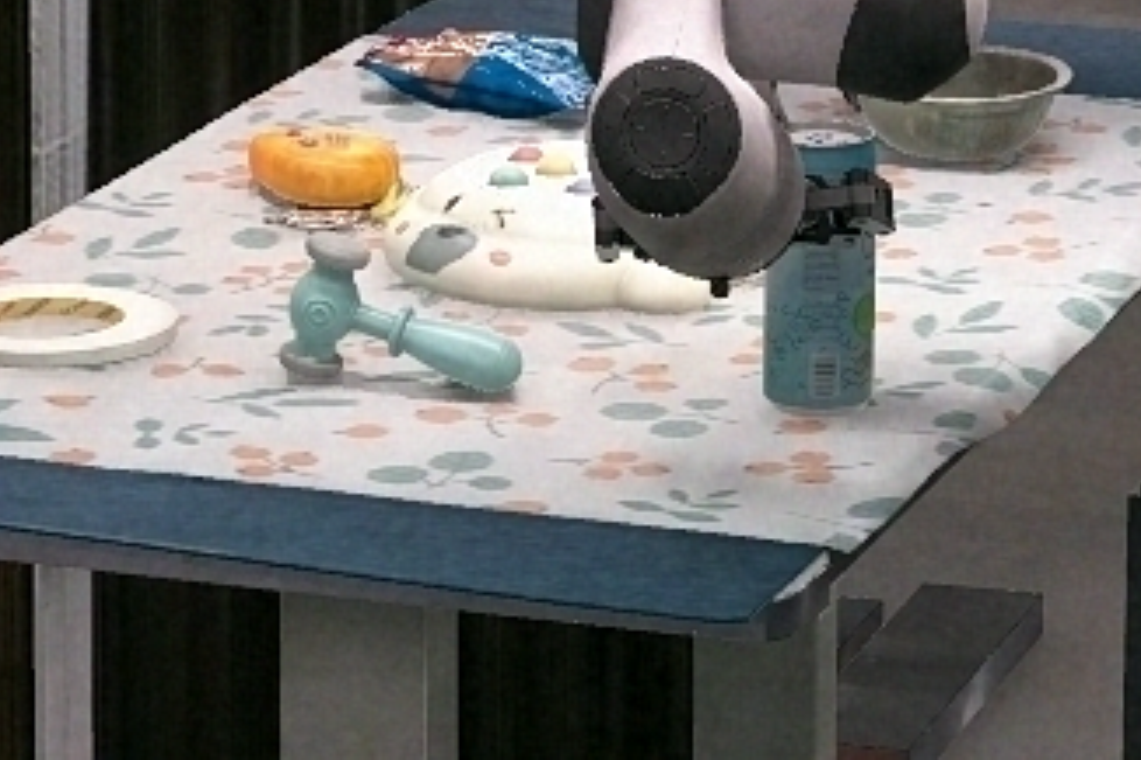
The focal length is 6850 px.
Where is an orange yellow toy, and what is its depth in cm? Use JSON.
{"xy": [355, 159], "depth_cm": 387.7}
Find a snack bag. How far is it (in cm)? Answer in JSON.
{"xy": [505, 61], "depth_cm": 409.4}
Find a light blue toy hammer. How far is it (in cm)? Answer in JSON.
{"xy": [435, 344], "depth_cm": 351.8}
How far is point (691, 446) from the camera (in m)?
3.43
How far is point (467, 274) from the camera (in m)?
3.69
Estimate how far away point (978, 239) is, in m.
3.82
